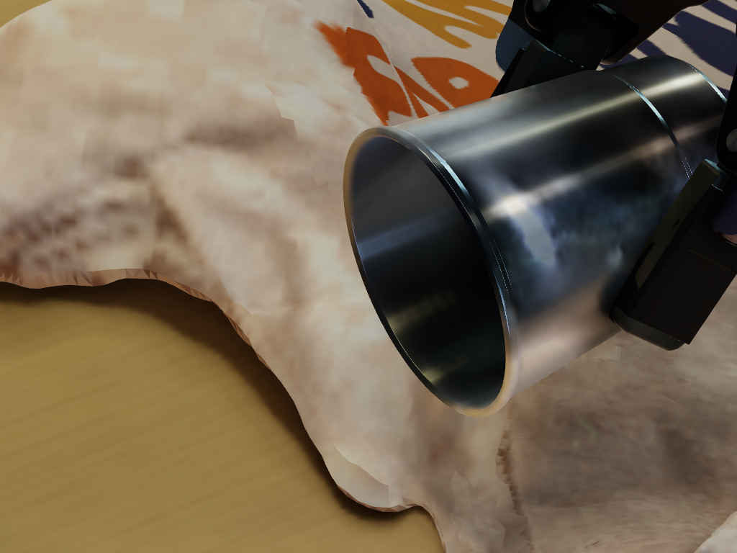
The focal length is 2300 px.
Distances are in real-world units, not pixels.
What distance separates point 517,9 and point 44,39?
15.4cm

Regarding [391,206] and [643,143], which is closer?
[643,143]

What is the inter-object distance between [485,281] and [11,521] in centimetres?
12.3

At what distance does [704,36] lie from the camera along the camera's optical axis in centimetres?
68.0

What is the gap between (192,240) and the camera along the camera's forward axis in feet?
1.877

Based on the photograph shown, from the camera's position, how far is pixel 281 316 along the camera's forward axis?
1.819 feet

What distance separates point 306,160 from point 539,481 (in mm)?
119

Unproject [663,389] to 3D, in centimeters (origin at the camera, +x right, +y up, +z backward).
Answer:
(6.8, -2.6, -53.5)

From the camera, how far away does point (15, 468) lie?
54.5 cm

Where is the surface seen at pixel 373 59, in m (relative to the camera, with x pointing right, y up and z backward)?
(0.001, 0.060, -0.632)

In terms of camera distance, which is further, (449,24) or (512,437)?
(449,24)

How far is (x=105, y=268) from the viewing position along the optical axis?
58.5cm

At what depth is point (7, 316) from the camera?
0.594 meters

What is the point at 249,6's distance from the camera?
2.037 ft

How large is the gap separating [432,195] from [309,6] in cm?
13.5

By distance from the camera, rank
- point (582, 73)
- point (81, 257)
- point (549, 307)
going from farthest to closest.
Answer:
1. point (81, 257)
2. point (582, 73)
3. point (549, 307)

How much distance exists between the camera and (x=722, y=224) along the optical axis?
18.13 inches

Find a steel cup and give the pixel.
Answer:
[551,207]
